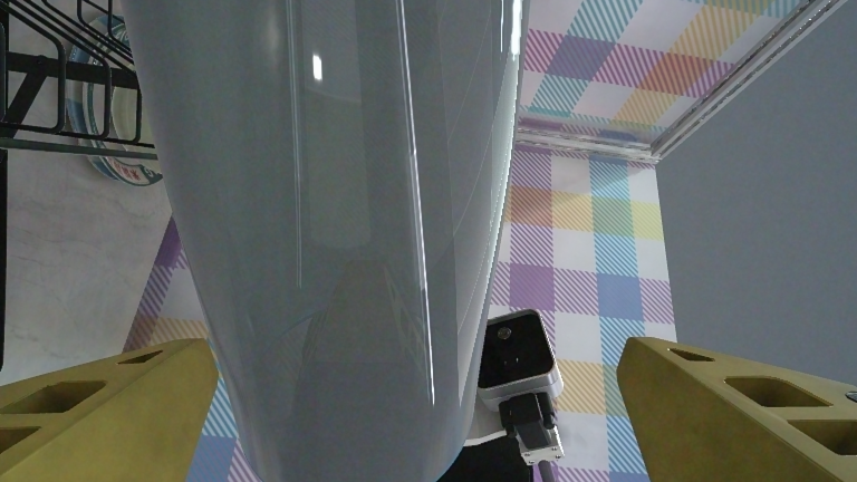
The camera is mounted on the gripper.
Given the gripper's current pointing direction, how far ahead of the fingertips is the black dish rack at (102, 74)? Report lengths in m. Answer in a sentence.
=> Projected onto the approach axis, the distance from the fingertips to the black dish rack at (102, 74) comes to 0.259 metres.
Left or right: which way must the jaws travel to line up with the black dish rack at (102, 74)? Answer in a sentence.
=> Relative to my fingers, the black dish rack at (102, 74) is on my left.
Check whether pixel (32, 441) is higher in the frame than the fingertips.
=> No.
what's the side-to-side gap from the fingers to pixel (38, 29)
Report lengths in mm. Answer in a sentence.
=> The side offset from the fingertips to pixel (38, 29) works out to 121 millimetres to the left.
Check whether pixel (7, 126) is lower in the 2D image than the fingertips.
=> No.
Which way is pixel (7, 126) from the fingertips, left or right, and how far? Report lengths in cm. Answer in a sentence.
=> The left/right displacement of pixel (7, 126) relative to the tool tip is 13.5 centimetres to the left.
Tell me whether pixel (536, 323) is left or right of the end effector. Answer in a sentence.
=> The lateral correction needed for pixel (536, 323) is to the right.
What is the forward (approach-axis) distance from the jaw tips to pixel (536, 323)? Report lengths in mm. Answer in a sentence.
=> The approach depth from the fingertips to pixel (536, 323) is about 100 millimetres.
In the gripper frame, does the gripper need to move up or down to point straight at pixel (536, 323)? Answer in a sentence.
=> In the gripper's frame, pointing straight at pixel (536, 323) requires the gripper to move down.
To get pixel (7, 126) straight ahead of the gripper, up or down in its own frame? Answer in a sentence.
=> For pointing at pixel (7, 126), the required vertical shift in the gripper's own frame is up.
